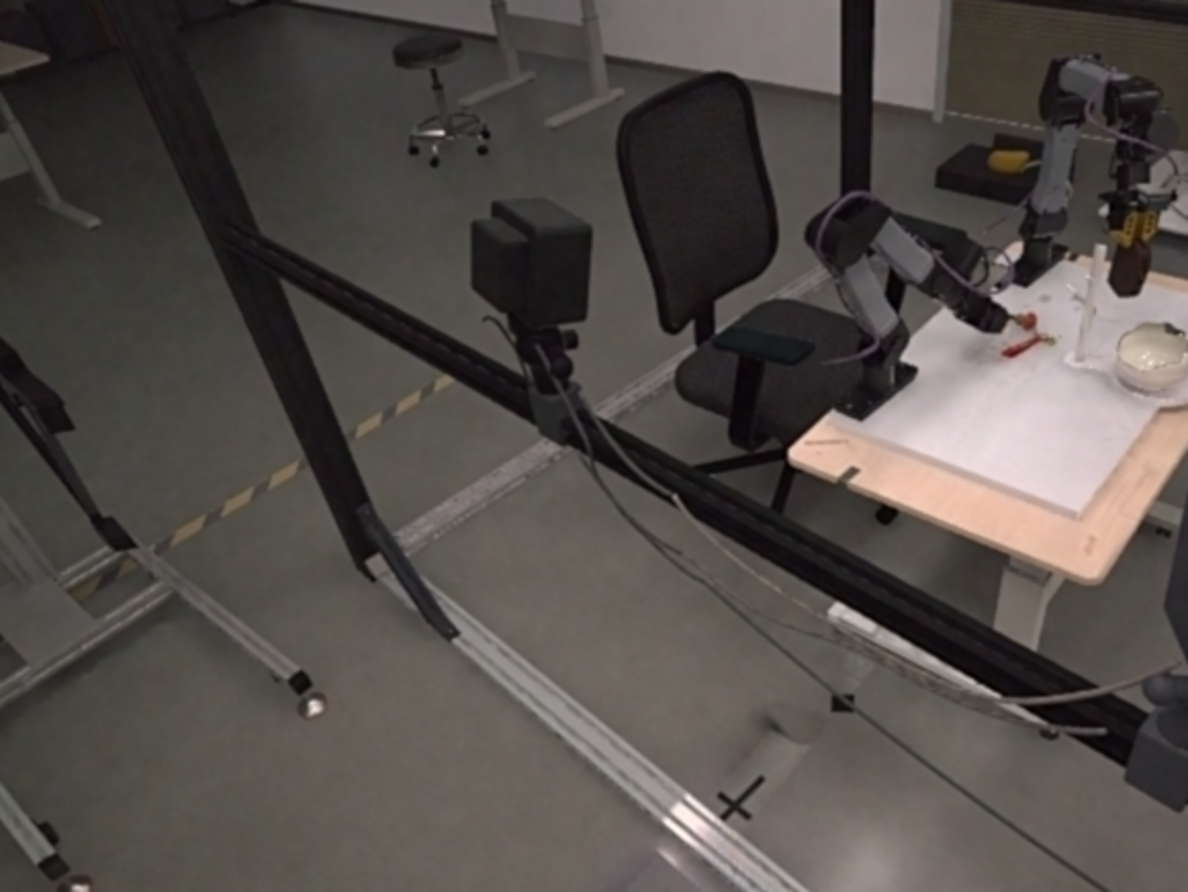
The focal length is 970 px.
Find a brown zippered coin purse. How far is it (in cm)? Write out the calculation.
Position in the image: (1129, 260)
Edges: (1119, 298), (1139, 237)
Size in the image = sqrt((1139 - 1119)^2 + (298 - 237)^2) = 64 px
Actual size: about 11.2 cm
Depth = focal length * actual size / size in the image = 970 * 11.2 / 64 = 169.8 cm
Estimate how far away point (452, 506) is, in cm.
268.2
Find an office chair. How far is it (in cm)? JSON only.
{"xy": [718, 166], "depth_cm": 236.5}
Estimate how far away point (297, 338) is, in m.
2.107
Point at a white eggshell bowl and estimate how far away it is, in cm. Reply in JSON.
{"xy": [1160, 346], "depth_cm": 185.9}
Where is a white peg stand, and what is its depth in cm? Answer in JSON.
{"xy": [1092, 365], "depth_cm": 189.7}
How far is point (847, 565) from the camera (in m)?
1.053
